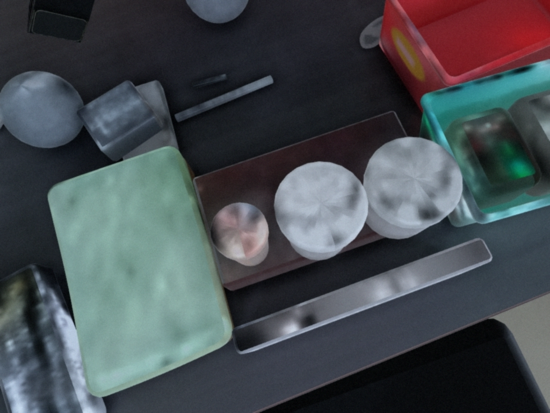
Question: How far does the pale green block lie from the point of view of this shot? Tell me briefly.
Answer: The pale green block sits about 9.3 inches away.

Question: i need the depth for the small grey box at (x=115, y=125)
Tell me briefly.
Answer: 11.2 inches, roughly.

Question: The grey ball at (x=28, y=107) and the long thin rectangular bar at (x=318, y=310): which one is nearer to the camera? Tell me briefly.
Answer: Pretty sure it's the long thin rectangular bar.

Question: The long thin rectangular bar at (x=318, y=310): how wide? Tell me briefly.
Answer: Somewhere near 0.6 inches.

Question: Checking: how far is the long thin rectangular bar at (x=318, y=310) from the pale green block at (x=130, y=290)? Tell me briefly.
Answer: I'd say 4.5 inches.

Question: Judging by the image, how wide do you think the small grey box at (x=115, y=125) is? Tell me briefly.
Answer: 1.9 inches wide.

